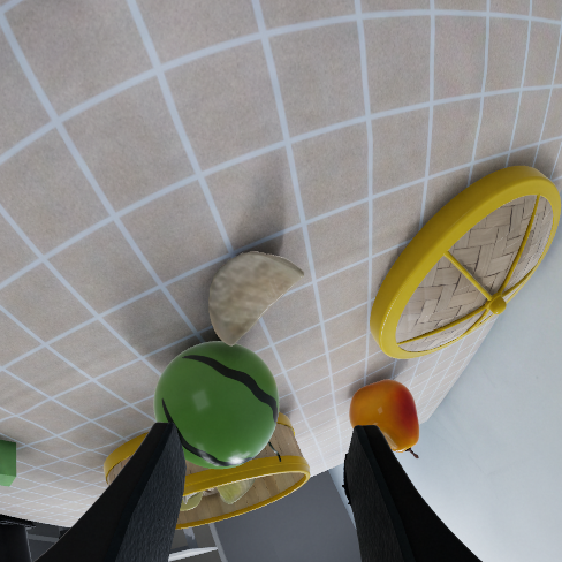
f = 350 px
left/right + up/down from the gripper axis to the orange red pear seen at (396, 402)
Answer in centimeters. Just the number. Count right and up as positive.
13.1, -17.9
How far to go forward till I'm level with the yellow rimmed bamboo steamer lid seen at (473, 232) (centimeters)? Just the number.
13.4
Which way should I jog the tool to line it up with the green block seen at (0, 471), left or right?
left
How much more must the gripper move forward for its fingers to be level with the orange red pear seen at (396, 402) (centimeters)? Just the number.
18.9
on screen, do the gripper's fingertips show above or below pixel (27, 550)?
above
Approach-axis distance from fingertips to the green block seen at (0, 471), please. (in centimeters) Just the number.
4.0
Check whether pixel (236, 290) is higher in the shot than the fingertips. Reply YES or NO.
YES
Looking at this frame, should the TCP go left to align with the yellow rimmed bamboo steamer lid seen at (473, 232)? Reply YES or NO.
NO
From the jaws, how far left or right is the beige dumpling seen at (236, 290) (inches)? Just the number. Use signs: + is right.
-0.7
